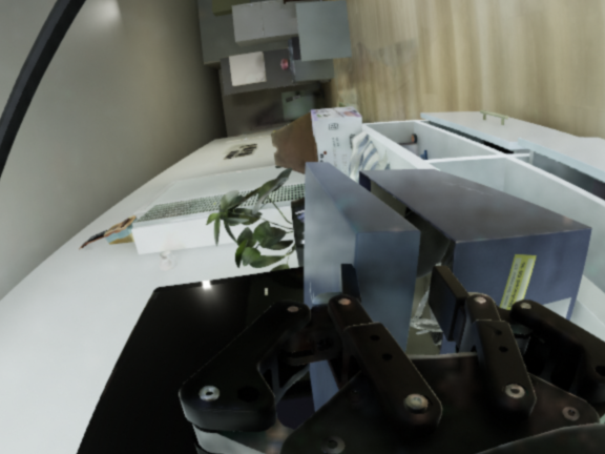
- Looking at this photo, what's the depth of the potted plant seen at <251, 259>, in centimetres?
= 94.2
- Where along the depth axis is the spot at pixel <95, 427>, counting from the camera, in centimetres?
= 42.5
- Camera-to-spot at pixel <533, 360> range, in centimetres?
= 10.5
